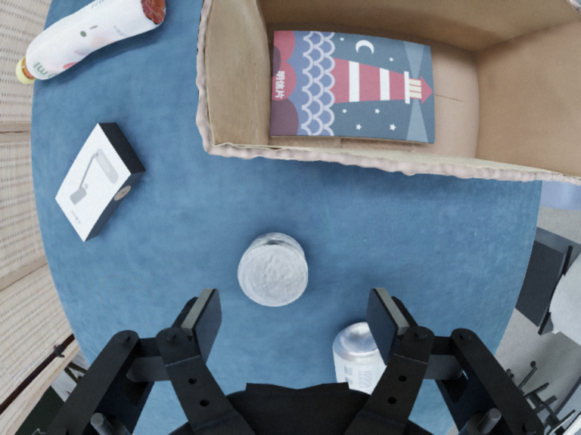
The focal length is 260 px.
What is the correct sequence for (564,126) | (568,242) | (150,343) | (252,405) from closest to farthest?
(252,405), (150,343), (564,126), (568,242)

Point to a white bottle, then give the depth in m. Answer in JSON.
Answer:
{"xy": [76, 33], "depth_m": 0.148}

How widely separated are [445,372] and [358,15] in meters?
0.26

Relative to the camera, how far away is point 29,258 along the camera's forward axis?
596 mm

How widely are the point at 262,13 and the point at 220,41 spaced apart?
13.7 centimetres

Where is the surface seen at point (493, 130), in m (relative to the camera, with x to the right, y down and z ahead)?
(0.198, -0.085, 0.190)

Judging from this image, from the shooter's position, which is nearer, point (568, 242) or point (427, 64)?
point (427, 64)

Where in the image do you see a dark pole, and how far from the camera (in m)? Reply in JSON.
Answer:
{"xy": [54, 352], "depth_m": 0.475}

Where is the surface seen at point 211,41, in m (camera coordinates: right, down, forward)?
(-0.029, -0.064, 0.076)

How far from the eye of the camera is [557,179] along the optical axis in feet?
0.25

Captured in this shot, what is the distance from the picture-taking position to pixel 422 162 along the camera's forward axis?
81 mm

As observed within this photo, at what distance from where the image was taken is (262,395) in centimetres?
6.2

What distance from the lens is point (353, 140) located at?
22.1 cm

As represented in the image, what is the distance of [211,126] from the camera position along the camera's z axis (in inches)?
3.17

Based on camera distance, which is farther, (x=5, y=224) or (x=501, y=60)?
(x=5, y=224)

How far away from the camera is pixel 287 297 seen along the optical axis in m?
0.22

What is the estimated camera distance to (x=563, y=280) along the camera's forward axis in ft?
0.81

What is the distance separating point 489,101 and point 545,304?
0.37 metres

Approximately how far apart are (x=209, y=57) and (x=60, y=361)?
1357 millimetres
